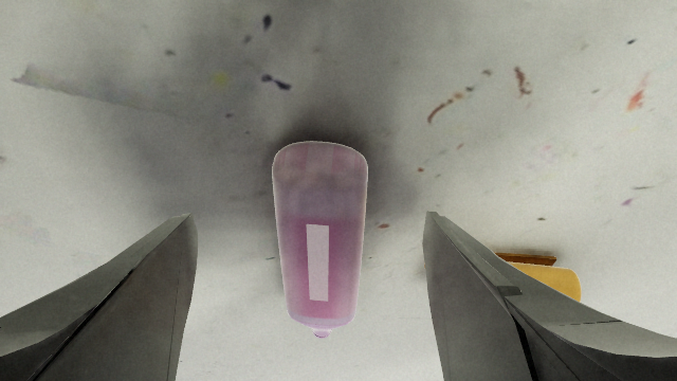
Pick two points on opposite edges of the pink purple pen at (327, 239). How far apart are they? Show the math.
Actual size ≈ 2.3 cm
Edge pixels: (278, 239), (363, 239)
Size in pixels = 363 - 278 = 85 px
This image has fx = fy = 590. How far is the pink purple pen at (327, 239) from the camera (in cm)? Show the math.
Distance from the camera = focal length * actual size / size in pixels = 590 * 2.3 / 85 = 16.0 cm
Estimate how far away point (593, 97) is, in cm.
13.1
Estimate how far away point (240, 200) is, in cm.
16.3
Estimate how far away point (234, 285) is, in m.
0.205
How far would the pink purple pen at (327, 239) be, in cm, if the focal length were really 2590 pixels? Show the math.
Distance from the camera = focal length * actual size / size in pixels = 2590 * 2.3 / 85 = 70.1 cm
